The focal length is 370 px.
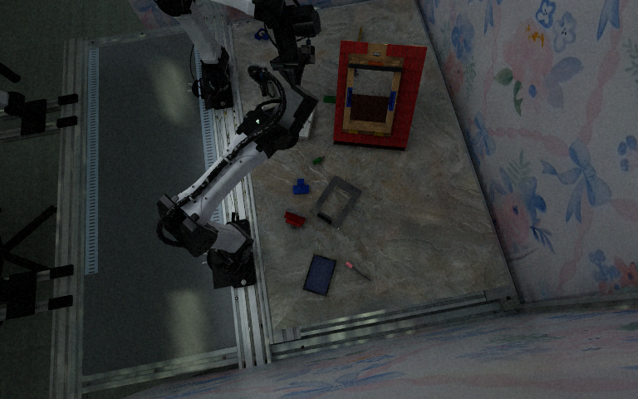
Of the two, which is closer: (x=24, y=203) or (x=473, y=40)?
(x=473, y=40)

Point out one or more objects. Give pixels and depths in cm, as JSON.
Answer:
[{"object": "pane", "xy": [322, 264], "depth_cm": 109.0}]

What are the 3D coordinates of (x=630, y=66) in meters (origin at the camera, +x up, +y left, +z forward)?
(0.223, -0.526, 0.627)

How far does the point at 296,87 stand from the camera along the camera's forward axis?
0.729m

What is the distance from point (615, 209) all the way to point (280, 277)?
80.3 centimetres

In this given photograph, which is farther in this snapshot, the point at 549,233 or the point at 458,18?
the point at 458,18

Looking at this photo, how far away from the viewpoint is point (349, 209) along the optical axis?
1142 millimetres

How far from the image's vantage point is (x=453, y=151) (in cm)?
119.3

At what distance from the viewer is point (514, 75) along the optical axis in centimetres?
94.1

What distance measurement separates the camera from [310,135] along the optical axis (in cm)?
122.9

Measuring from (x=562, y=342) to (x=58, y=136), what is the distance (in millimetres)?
2516

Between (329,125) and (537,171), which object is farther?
(329,125)

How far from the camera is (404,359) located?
528 millimetres

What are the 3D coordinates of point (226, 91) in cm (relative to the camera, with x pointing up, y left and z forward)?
(37.1, 31.9, 128.3)

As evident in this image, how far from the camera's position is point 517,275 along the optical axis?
109.4cm

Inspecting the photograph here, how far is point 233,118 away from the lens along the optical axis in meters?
1.261

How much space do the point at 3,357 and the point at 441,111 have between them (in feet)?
7.335

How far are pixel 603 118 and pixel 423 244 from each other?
54.5 centimetres
